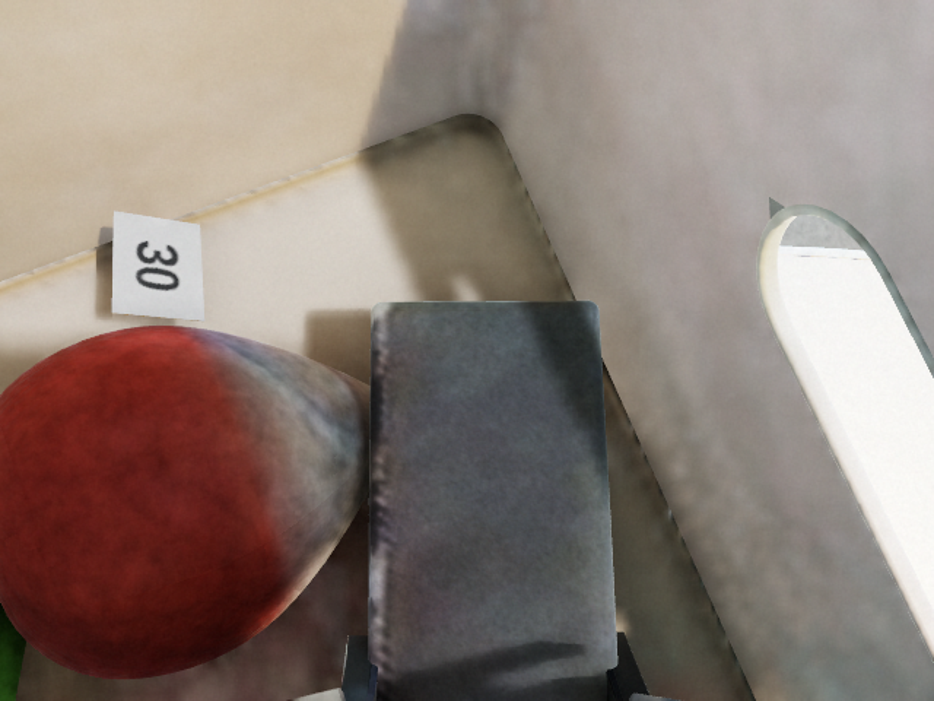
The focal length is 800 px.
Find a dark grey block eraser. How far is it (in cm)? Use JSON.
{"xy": [518, 449], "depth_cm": 16.8}
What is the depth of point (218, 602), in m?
0.15
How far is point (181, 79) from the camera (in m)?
0.17
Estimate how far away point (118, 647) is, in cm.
14.7
